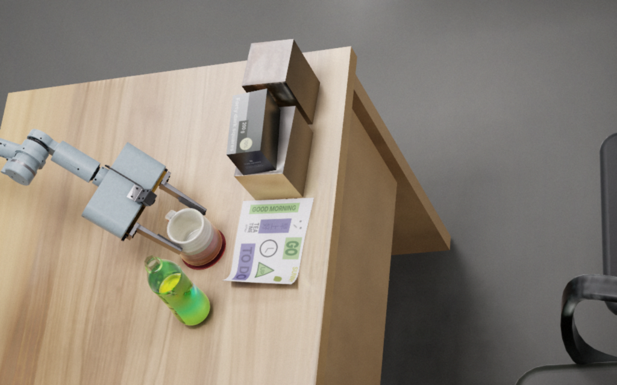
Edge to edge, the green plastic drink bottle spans 0.06 m.
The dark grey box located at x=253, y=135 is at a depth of 3.06 m.
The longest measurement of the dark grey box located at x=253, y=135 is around 0.15 m.
